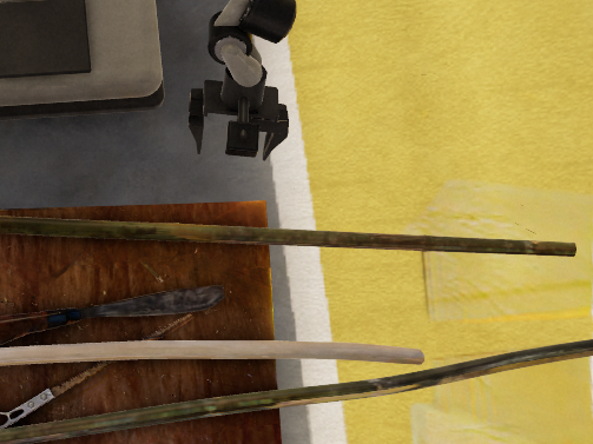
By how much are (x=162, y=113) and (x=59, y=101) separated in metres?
0.253

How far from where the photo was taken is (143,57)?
275.1 cm

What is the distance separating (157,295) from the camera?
2.161 metres

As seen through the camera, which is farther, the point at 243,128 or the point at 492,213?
the point at 492,213

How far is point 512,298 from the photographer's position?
2.984 meters

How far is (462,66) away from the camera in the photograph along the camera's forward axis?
3064 mm

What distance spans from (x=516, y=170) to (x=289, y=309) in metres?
0.566

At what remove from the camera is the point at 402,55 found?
3.046 m

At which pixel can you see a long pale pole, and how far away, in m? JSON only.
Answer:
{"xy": [31, 356], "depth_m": 2.089}

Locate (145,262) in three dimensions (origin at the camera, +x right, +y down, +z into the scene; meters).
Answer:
(-0.227, 0.060, 2.177)

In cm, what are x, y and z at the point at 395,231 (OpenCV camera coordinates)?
(20.2, 1.9, 297.1)

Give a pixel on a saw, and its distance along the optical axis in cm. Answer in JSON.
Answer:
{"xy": [65, 386], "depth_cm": 211.5}

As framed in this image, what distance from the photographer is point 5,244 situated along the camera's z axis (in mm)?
2147

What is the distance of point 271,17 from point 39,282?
58.0 centimetres

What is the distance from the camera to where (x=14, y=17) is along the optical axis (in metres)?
2.717

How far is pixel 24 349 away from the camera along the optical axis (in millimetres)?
2091

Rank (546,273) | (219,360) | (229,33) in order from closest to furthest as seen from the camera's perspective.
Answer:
(229,33)
(219,360)
(546,273)

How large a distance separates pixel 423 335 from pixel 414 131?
42.4cm
